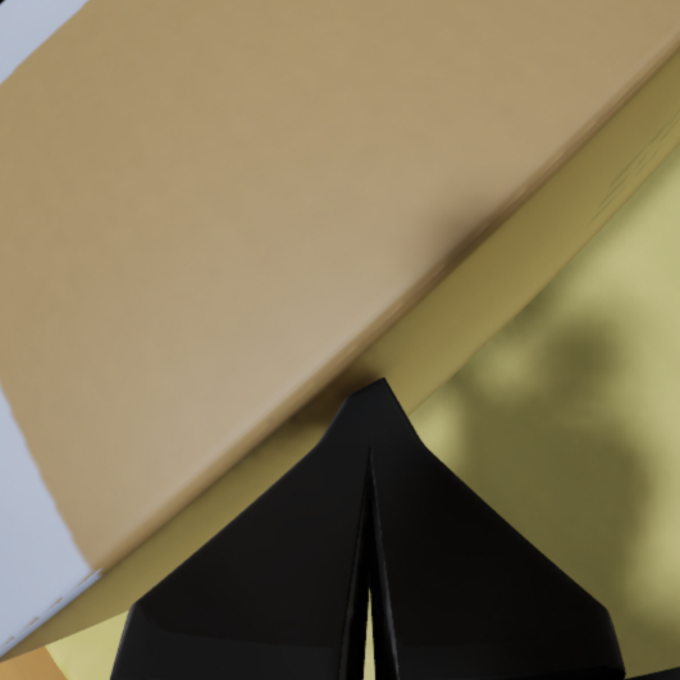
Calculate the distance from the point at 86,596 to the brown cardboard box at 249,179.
~7.8 cm
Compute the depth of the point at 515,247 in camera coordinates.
~10.5 cm
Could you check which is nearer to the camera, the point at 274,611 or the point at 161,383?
The point at 274,611
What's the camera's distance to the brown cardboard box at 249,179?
~8.9 cm
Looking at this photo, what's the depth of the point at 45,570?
~8.6 cm
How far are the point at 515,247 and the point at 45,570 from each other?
~10.3 cm
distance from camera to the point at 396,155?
~8.4 cm
